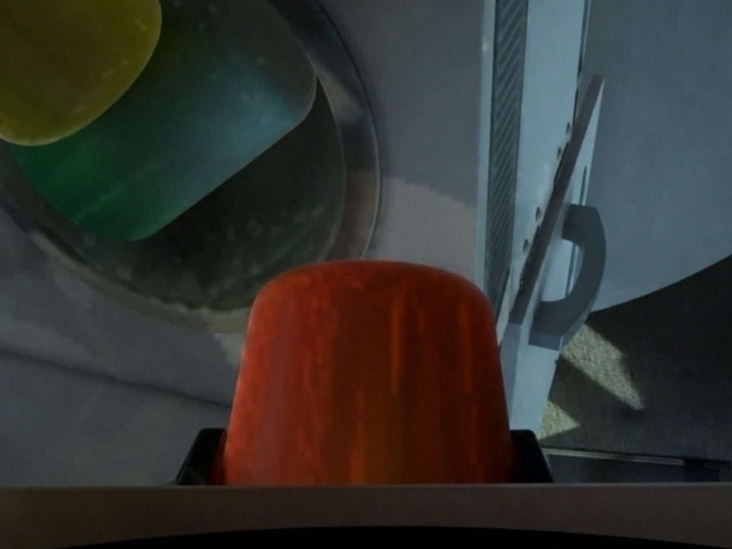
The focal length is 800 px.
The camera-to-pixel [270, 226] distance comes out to 31.4 cm.
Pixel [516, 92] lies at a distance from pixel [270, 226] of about 10.7 cm.
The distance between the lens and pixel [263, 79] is 23.9 cm.
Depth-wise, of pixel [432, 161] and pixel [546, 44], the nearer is pixel [432, 161].
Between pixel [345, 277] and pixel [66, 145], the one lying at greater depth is pixel [66, 145].
